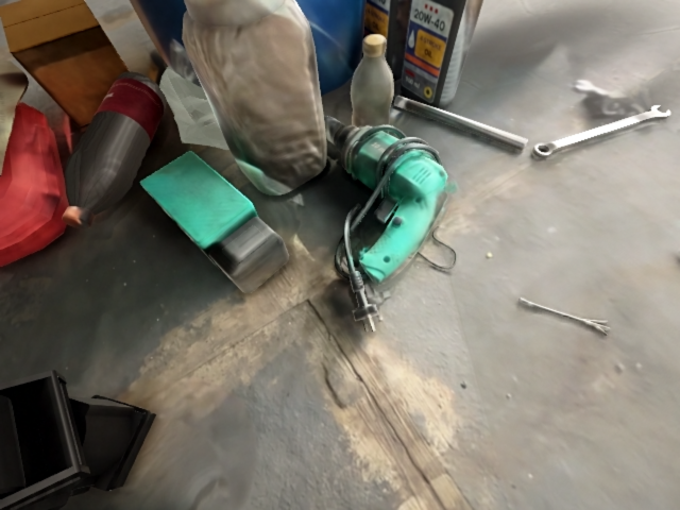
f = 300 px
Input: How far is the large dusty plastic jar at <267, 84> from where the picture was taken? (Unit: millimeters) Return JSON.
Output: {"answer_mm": 304}
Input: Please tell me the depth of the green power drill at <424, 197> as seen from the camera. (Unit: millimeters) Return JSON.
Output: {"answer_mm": 371}
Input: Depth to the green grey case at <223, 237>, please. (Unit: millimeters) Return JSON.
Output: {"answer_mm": 352}
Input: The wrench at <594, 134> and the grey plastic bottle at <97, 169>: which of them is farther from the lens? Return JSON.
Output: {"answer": "wrench"}
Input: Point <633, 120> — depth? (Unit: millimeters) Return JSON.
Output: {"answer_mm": 481}
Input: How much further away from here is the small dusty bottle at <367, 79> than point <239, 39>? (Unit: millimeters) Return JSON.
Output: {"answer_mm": 113}
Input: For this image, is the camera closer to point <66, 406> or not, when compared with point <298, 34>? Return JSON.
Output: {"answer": true}
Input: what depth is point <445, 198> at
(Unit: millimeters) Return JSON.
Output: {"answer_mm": 384}
